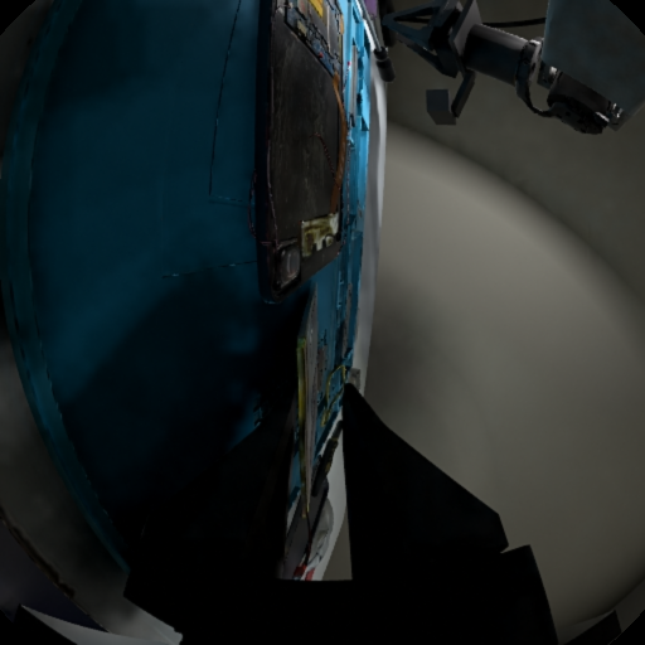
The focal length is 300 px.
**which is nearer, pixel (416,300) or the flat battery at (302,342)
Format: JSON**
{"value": "flat battery at (302,342)"}

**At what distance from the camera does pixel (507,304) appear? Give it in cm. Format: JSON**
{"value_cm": 54.4}

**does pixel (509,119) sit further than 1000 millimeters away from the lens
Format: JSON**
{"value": false}

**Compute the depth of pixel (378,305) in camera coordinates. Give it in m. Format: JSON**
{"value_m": 0.627}

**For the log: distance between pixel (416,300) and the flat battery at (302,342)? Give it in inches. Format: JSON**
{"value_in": 21.4}

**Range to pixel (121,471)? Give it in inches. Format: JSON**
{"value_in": 2.2}

